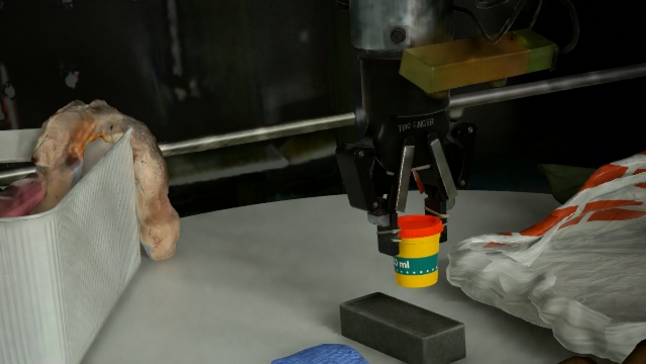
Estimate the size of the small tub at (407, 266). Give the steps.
Real size ≈ 4.7 cm
Opposite edges: (416, 237), (416, 288)
Size in the image = 288 − 237 = 51 px
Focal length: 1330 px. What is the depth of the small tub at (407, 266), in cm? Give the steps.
Distance from the camera = focal length × real size ÷ size in the image = 1330 × 4.7 ÷ 51 = 122.6 cm
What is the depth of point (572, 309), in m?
1.12
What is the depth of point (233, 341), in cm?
125.1
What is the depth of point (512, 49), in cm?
108.0
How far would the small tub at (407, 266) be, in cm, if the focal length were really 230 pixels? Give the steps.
Distance from the camera = focal length × real size ÷ size in the image = 230 × 4.7 ÷ 51 = 21.2 cm
